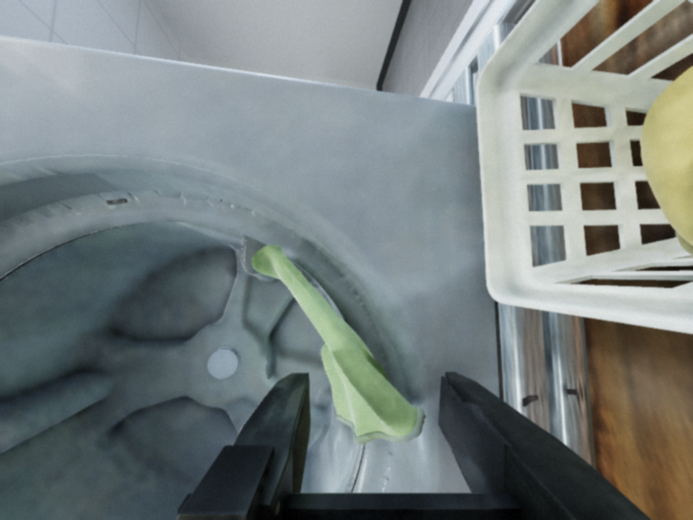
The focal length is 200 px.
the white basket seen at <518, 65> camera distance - 0.08 m
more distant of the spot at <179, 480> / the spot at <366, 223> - the spot at <179, 480>
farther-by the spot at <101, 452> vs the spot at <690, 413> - 0.09 m
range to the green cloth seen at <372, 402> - 0.07 m
